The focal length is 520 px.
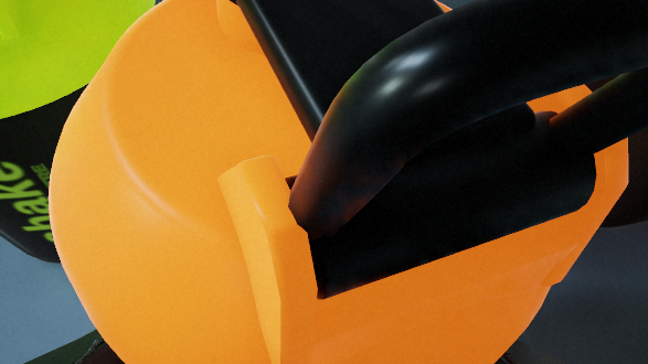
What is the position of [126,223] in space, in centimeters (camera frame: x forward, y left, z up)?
(6.5, 2.4, -0.5)

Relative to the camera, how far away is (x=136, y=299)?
0.214 feet

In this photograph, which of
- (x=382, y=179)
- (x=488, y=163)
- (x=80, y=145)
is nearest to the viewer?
(x=382, y=179)

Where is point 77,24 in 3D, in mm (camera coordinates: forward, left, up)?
(119, 56, 36)

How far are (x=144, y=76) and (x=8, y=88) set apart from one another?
0.201 ft

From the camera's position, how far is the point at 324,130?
0.03m

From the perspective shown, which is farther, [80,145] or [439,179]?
[80,145]

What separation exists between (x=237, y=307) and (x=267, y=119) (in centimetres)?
2.5

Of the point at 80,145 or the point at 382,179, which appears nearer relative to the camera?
the point at 382,179

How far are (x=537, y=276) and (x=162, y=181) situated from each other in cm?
4.9

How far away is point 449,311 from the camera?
0.07 m

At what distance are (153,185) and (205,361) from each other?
0.073 ft

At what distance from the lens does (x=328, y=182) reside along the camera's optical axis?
0.03 metres

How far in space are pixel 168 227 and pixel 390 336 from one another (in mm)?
29

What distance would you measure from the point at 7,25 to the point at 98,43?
0.02m

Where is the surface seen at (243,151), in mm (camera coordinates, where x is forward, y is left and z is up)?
(67, 10, 4)

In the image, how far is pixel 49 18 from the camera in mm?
115

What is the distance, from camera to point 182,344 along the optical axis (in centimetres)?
6.4

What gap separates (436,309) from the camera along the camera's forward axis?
6.2 centimetres

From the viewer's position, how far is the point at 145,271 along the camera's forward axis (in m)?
0.06

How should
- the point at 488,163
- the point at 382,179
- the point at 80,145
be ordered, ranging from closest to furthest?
1. the point at 382,179
2. the point at 488,163
3. the point at 80,145

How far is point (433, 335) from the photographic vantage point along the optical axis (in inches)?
2.56
